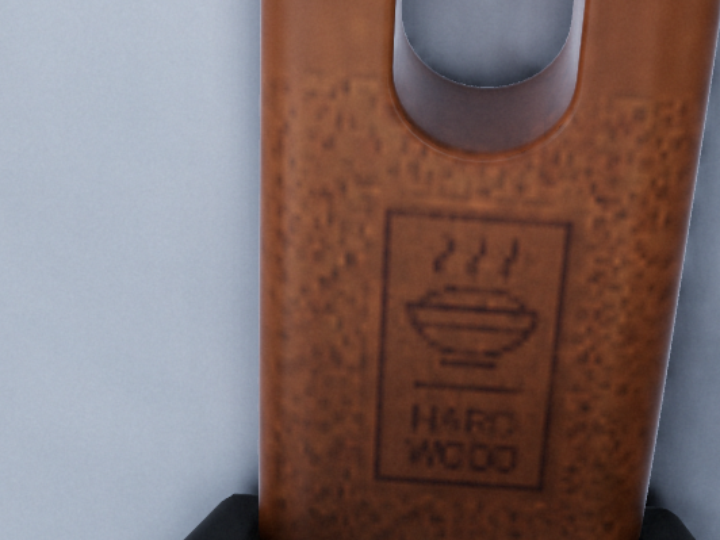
### Guess how far the point at column 559, row 168 is from the lens. Use cm. Use a full sentence.
Measured from the camera, the point at column 559, row 168 is 8.9 centimeters away.

### Give me the range from the camera to the point at column 421, row 213. Use cm. Use a full sentence.
The range from the camera to the point at column 421, row 213 is 9.2 centimeters.

### In this picture, how far from the camera is the point at column 351, row 66 in cm? Use a full sentence.
The point at column 351, row 66 is at a depth of 8.7 centimeters.

### In this picture, how far from the camera is the point at column 527, row 114 in cm? Use a full sentence.
The estimated depth of the point at column 527, row 114 from the camera is 9.2 centimeters.

### In this picture, how far from the camera is the point at column 709, row 62 in cm? Use a full sentence.
The z-distance from the camera to the point at column 709, row 62 is 8.7 centimeters.

### I need the actual distance from the point at column 527, row 114 to the point at column 559, row 168, not the on-screen one. Use cm. Use a full sentence.
As the crow flies, the point at column 527, row 114 to the point at column 559, row 168 is 0.5 centimeters.

